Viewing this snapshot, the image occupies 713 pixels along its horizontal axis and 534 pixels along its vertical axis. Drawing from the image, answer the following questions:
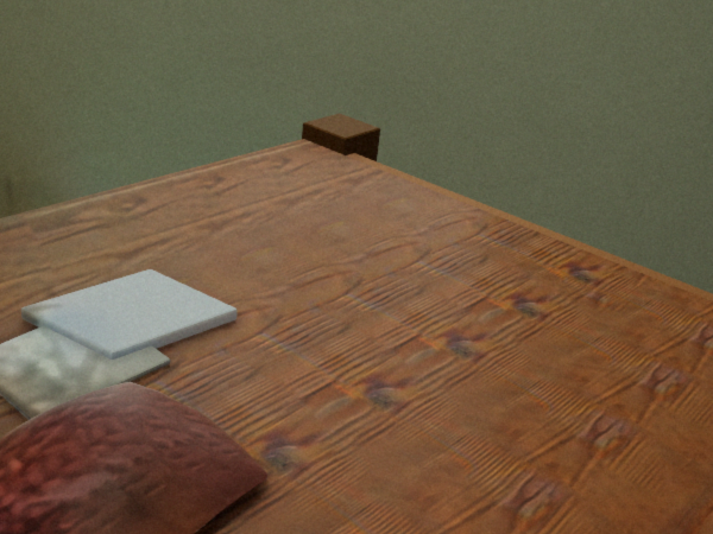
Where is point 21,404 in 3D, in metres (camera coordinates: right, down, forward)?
(-0.205, 0.083, 0.565)

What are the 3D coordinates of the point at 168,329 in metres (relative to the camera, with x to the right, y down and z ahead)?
(-0.135, 0.044, 0.645)

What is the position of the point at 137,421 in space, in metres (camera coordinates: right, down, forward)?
(-0.124, 0.086, 0.514)

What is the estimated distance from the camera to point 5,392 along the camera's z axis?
1.882 ft

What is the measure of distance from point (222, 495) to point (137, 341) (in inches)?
6.66

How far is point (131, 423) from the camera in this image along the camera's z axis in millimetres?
511

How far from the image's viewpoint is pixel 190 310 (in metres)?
0.67

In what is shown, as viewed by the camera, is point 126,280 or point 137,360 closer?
point 137,360

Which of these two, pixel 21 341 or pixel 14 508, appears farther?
pixel 21 341

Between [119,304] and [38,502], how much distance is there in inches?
8.73

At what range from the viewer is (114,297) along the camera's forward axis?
26.63 inches

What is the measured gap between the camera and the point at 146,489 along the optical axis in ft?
1.57

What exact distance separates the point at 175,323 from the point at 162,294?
0.04 meters

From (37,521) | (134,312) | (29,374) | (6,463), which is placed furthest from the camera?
(134,312)

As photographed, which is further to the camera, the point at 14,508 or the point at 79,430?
the point at 79,430

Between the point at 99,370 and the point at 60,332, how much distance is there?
53mm

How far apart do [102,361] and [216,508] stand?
16.8 centimetres

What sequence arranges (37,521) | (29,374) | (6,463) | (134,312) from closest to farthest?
(37,521), (6,463), (29,374), (134,312)

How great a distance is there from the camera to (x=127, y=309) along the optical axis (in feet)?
2.18

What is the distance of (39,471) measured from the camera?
48.0 centimetres

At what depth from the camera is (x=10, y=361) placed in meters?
0.60

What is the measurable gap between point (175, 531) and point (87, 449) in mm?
65

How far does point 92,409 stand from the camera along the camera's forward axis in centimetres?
51.9
